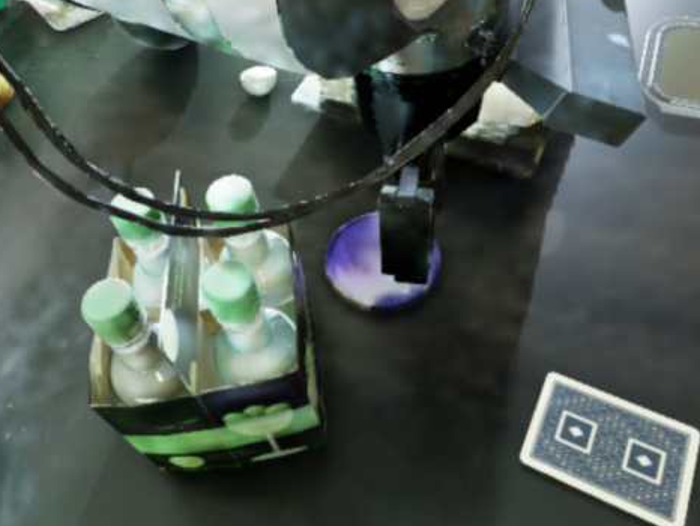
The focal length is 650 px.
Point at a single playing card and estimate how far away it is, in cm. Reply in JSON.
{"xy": [646, 454], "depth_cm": 38.0}
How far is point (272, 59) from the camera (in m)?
0.20
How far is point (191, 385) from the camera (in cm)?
32.5
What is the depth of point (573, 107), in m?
0.27
